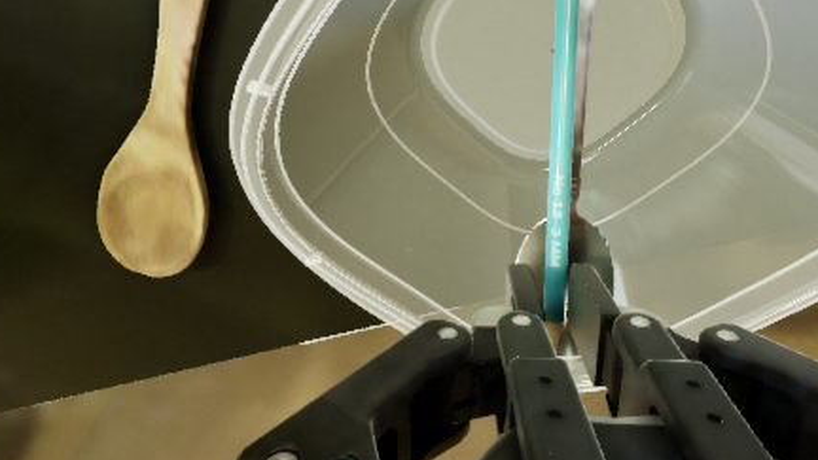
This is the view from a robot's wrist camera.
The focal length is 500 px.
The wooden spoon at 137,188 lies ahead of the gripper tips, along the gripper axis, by 67 mm.
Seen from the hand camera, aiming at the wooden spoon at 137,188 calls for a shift up.
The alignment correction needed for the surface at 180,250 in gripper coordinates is 166 mm to the left and 15 mm down.
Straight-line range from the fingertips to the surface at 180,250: 183 mm.
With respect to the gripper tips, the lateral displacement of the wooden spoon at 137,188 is 176 mm to the left.
